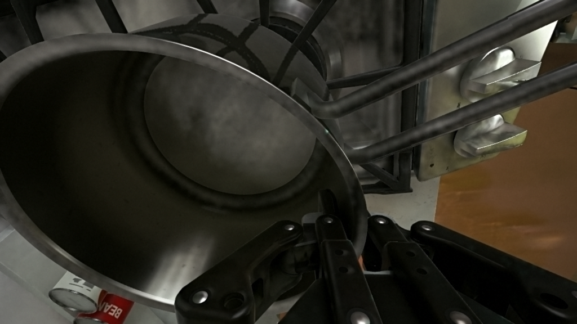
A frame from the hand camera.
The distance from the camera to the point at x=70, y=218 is 15.7 cm.
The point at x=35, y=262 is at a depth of 43.5 cm.
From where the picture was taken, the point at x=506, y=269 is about 9.2 cm away.
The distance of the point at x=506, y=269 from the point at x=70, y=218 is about 21.3 cm.
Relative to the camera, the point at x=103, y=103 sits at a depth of 17.3 cm.
